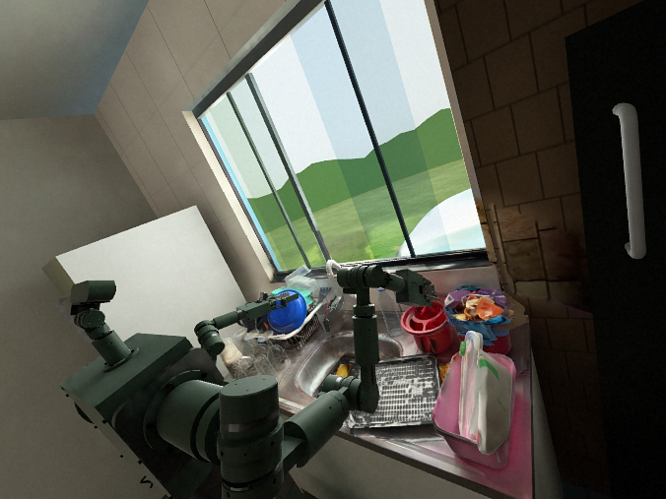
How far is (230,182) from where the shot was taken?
4.884 ft

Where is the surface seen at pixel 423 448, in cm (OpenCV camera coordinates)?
(23.0, 50.0, 67.5)

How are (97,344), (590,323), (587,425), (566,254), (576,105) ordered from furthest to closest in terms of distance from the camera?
(587,425)
(590,323)
(566,254)
(97,344)
(576,105)

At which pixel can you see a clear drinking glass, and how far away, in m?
(277, 353), 1.180 m

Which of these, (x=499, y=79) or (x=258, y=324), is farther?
(x=258, y=324)

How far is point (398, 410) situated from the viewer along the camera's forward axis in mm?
779

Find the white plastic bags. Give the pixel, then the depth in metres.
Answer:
[481,392], 0.548 metres

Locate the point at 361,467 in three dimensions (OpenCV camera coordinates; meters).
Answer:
(0.103, 0.763, 0.952)

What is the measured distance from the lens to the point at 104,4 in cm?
107.5

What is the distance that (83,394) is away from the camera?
0.556 metres

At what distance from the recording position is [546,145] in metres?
0.655

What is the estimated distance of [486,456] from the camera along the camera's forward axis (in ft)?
1.845

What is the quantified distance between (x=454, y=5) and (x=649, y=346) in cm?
84.1

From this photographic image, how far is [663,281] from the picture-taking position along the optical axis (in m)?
0.419

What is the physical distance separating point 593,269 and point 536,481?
0.549 m

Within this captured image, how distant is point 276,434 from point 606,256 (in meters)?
0.620

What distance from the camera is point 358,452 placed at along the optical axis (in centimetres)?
90.9

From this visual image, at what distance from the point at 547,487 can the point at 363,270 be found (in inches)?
33.43
